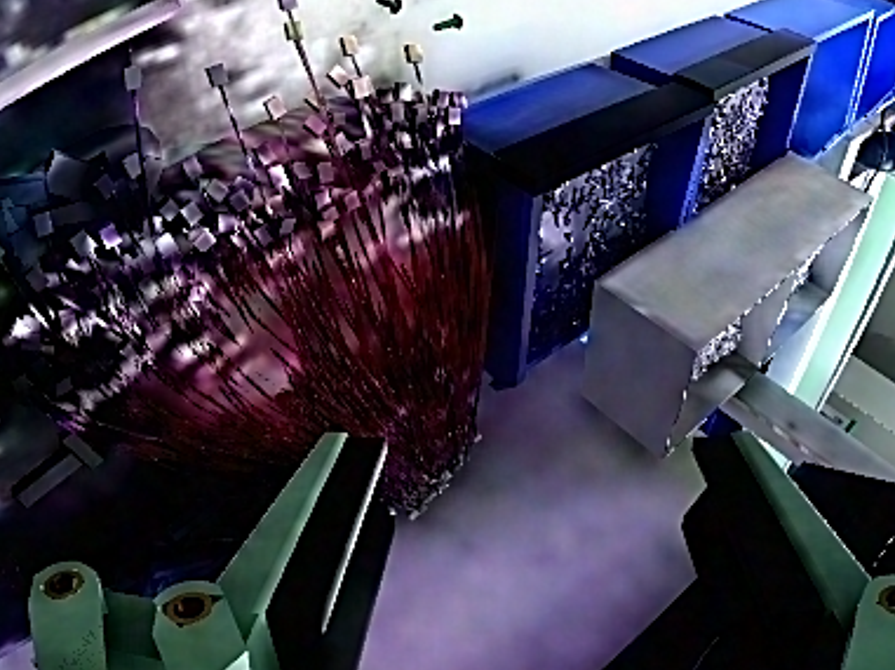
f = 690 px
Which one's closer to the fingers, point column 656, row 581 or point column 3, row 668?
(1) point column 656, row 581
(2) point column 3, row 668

1

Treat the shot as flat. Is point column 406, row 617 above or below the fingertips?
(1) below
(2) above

1

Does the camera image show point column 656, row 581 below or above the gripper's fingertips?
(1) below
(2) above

1

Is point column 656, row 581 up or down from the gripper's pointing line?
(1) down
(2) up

1

